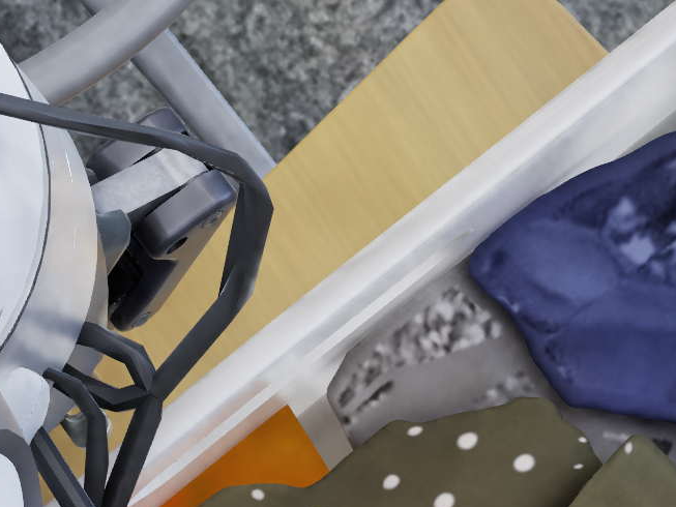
quick q: the spot at [440, 489] under 39 in from the cam?
yes
From the camera, how far is the spot at [462, 373] (inches)? Just the number.
21.6
Distance from camera to the spot at [561, 190]: does it exceed 40 in?
no
I want to know how far the spot at [208, 390] is from the camera. [inches] Just the number.
18.2
Given 40 in, is the spot at [452, 267] nearer the camera than that?
yes
Is the spot at [630, 27] less than 30 in out from the lens?
no
Could you estimate how far the spot at [576, 468] is from the camera (inches)? Just the number.
20.1
